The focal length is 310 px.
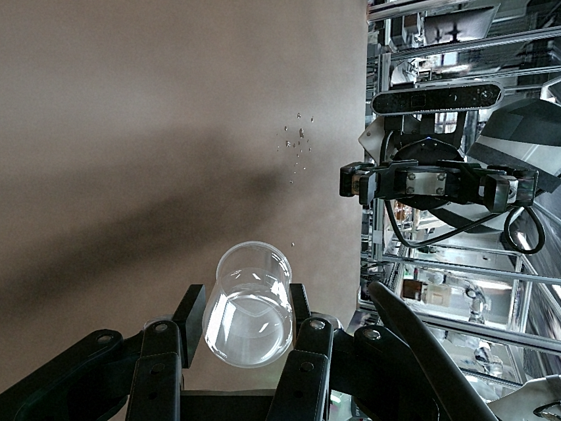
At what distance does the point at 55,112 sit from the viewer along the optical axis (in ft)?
0.737

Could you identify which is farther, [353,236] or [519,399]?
[353,236]

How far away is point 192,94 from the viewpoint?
356 mm

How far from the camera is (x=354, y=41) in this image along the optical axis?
1007 mm

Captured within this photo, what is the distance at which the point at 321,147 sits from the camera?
79.3cm

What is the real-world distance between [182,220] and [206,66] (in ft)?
0.636

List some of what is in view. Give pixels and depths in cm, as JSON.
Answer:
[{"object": "small clear cup", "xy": [254, 323], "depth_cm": 13.9}]

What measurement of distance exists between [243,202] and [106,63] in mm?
262

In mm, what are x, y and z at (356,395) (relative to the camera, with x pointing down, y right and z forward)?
(64, 26, 108)

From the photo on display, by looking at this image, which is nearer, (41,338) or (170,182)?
(41,338)

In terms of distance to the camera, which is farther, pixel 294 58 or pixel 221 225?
pixel 294 58

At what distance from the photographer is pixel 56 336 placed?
237 mm

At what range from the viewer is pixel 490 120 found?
417 mm

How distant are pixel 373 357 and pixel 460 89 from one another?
1.010 ft

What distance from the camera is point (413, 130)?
1.244ft

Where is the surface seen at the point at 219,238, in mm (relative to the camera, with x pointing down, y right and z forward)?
(39, -86, 427)

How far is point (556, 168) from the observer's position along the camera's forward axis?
0.388 meters

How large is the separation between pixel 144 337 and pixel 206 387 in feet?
1.257
